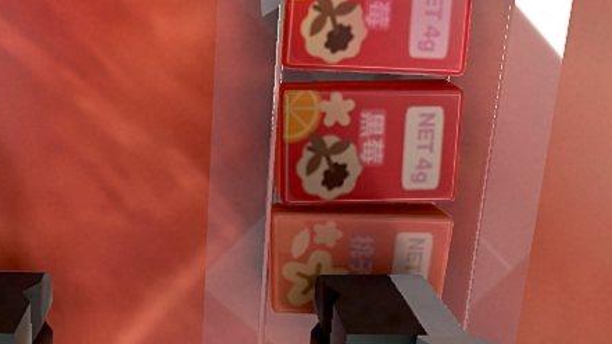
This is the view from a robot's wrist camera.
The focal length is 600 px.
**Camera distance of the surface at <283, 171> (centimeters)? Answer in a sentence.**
The distance from the camera to the surface at <283, 171> is 8.3 cm.

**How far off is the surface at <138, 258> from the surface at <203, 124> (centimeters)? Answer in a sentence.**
distance from the surface at <203, 124> to the surface at <138, 258> is roughly 2.4 cm

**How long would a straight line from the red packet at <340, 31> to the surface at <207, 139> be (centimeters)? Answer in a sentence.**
The red packet at <340, 31> and the surface at <207, 139> are 2.6 cm apart.

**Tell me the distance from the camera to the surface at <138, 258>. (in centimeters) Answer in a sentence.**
Relative to the camera, the surface at <138, 258> sits at a depth of 9.2 cm.

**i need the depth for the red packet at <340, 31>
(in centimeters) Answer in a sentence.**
The range from the camera to the red packet at <340, 31> is 7.8 cm.

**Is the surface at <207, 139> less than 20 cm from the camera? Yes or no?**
yes

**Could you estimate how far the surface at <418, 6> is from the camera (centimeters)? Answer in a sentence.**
In this image, the depth of the surface at <418, 6> is roughly 7.9 cm.

